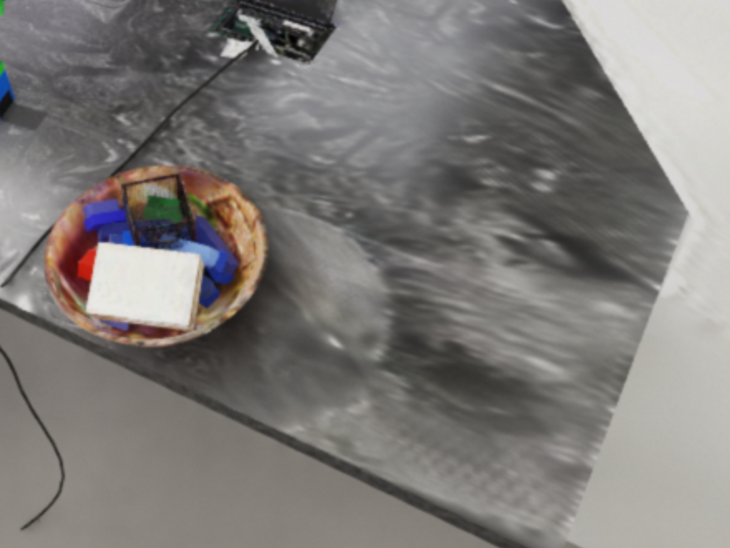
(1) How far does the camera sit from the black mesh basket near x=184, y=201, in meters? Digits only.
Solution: 1.62
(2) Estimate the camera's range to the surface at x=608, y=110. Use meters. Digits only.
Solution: 1.88
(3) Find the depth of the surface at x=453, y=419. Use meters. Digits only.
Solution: 1.50
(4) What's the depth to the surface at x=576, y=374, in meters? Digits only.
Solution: 1.56
